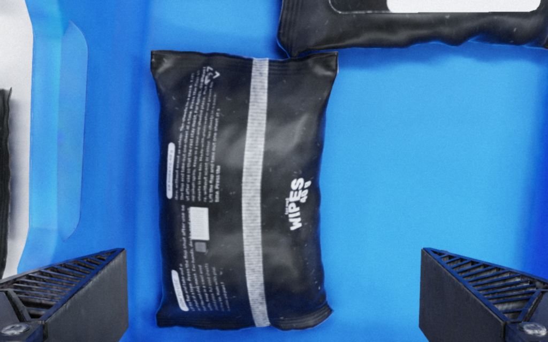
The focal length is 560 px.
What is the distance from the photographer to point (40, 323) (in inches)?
4.52

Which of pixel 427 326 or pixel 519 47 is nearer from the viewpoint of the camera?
pixel 427 326

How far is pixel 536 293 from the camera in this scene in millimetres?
132

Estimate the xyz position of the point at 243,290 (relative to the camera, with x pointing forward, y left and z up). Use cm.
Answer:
(24.7, 1.3, -5.3)

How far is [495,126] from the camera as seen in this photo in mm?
268

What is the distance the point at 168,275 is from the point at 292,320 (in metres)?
0.064

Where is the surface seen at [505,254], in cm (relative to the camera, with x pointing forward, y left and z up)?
(27.5, -11.4, -4.1)

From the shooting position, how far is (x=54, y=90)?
0.192m

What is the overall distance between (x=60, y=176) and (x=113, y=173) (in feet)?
0.128

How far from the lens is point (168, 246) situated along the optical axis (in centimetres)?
23.9

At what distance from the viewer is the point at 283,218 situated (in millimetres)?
235

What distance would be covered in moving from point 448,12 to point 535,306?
0.142 metres

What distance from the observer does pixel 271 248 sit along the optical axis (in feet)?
0.776

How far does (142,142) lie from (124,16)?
0.059 m

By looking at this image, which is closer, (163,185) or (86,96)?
(86,96)

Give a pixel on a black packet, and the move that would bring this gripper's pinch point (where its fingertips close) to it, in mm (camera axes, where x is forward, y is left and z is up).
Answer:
(251, 240), offset (39, 9, 5)

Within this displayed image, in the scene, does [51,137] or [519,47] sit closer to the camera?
[51,137]

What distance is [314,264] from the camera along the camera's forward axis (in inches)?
9.78
